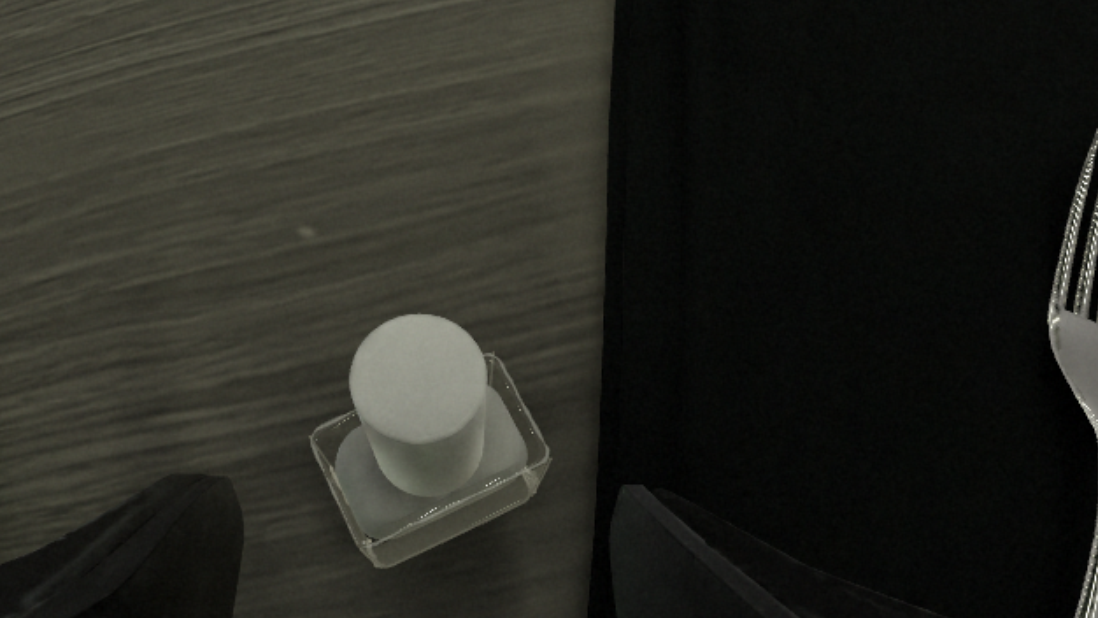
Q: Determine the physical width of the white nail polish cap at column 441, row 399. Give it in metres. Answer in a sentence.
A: A grasp on the white nail polish cap at column 441, row 399 requires a jaw opening of about 0.015 m.
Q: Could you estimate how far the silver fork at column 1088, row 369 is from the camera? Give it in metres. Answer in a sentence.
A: The silver fork at column 1088, row 369 has a depth from the camera of 0.151 m.
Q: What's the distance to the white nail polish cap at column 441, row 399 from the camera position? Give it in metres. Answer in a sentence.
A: The z-distance from the camera to the white nail polish cap at column 441, row 399 is 0.098 m.
